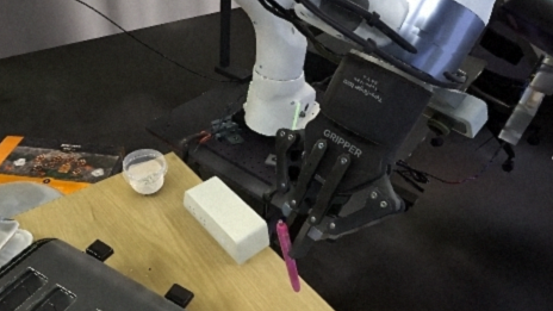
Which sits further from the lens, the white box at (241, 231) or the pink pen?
The white box

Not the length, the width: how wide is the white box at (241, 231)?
9.4 centimeters

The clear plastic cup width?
8.8 centimeters

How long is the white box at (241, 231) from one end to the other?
18.7 centimeters

